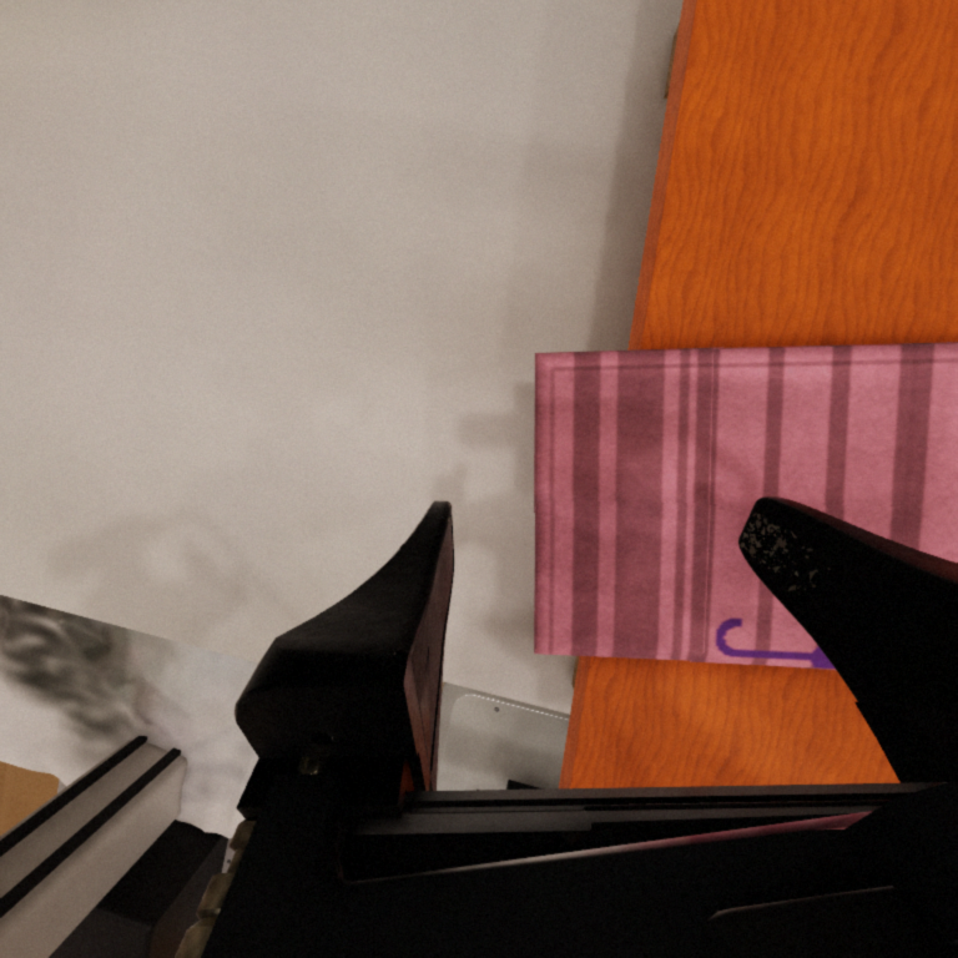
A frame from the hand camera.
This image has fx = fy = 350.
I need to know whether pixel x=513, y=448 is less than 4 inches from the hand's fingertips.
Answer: no
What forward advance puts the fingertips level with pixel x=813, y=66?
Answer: 4.5 inches
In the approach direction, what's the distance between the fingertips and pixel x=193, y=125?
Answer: 10.8 inches
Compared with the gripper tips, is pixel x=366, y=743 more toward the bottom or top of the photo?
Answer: bottom
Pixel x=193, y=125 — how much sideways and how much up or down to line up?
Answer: 10.2 inches to the left, 7.0 inches up
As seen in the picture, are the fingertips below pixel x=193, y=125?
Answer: yes
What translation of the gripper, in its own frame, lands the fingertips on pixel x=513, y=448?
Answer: 0.5 inches to the left, 1.5 inches down, 5.7 inches forward
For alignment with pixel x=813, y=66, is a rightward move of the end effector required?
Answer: yes
